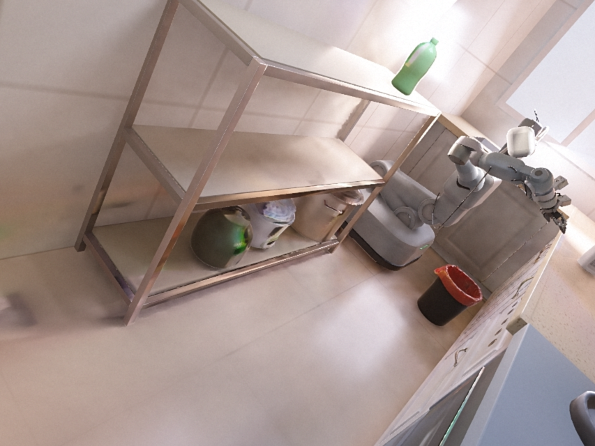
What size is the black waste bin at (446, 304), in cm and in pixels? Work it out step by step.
Actual span ≈ 21.2 cm
Edge pixels: (425, 290), (453, 318)
Span in the image = √((453 - 425)² + (318 - 290)²) = 40 px
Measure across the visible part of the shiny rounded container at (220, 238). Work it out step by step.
Actual span ≈ 24.9 cm
Edge pixels: (204, 263), (241, 207)
Span in the image = √((241 - 204)² + (263 - 207)²) = 67 px
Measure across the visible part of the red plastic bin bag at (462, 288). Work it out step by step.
Actual span ≈ 26.2 cm
Edge pixels: (441, 267), (477, 303)
Span in the image = √((477 - 441)² + (303 - 267)²) = 51 px
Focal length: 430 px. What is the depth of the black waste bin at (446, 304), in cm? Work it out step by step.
Depth = focal length × actual span / span in the image = 430 × 21.2 / 40 = 227.9 cm
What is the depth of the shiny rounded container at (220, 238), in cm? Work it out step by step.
Depth = focal length × actual span / span in the image = 430 × 24.9 / 67 = 159.8 cm
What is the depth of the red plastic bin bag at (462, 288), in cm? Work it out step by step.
Depth = focal length × actual span / span in the image = 430 × 26.2 / 51 = 220.9 cm
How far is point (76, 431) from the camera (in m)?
1.075
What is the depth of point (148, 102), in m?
1.256
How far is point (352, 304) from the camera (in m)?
2.138
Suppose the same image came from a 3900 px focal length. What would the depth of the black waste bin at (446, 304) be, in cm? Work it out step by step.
Depth = focal length × actual span / span in the image = 3900 × 21.2 / 40 = 2067.0 cm
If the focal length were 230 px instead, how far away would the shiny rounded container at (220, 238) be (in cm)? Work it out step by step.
Depth = focal length × actual span / span in the image = 230 × 24.9 / 67 = 85.5 cm
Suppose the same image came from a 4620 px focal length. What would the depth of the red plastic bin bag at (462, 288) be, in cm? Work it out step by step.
Depth = focal length × actual span / span in the image = 4620 × 26.2 / 51 = 2373.4 cm
